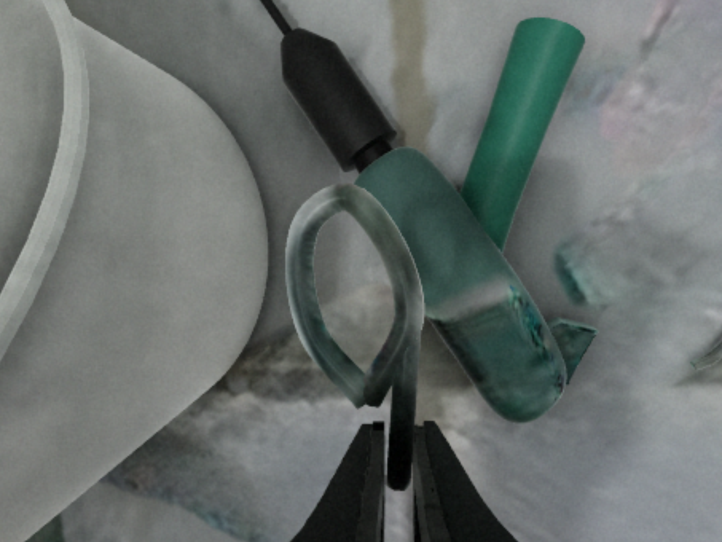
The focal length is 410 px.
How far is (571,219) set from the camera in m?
0.243

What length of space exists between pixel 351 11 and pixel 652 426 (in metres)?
0.320

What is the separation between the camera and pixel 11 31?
0.135m

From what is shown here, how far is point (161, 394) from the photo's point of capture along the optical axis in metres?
0.197

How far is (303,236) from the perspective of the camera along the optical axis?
3.76 inches

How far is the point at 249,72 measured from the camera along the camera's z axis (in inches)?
10.77

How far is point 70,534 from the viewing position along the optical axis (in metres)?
0.354

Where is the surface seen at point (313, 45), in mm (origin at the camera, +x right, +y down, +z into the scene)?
(-24, -119, 217)

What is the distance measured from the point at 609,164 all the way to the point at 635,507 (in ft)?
0.716

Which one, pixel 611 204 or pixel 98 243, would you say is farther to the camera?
pixel 611 204

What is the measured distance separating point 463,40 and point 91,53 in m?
0.192

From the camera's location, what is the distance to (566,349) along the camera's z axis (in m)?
0.224

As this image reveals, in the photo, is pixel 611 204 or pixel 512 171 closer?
pixel 512 171

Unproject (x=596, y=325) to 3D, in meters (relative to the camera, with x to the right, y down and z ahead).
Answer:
(0.147, 0.034, 0.248)

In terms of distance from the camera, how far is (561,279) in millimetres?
248

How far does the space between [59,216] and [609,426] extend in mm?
298

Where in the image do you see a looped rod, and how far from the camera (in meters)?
(400,372), 0.092 meters

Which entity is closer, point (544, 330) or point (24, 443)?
point (24, 443)

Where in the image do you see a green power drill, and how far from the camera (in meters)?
(472, 238), 0.209 meters
